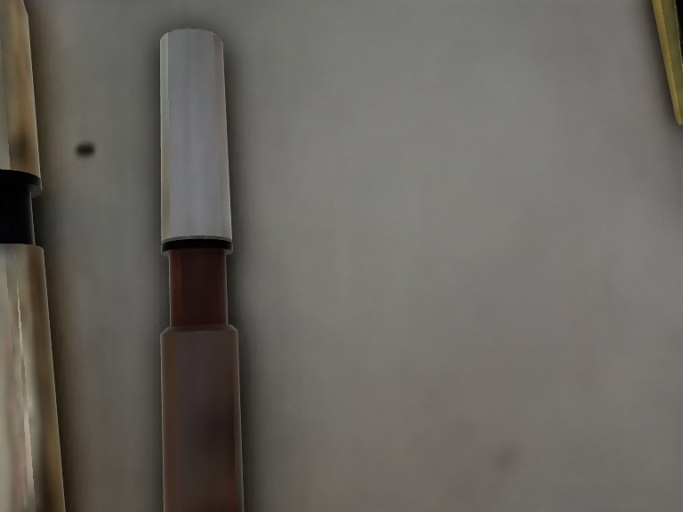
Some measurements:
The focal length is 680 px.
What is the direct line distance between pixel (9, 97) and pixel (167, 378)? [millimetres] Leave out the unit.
60
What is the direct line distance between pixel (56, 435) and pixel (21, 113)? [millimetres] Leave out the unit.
61
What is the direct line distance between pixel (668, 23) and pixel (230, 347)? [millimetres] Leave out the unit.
114
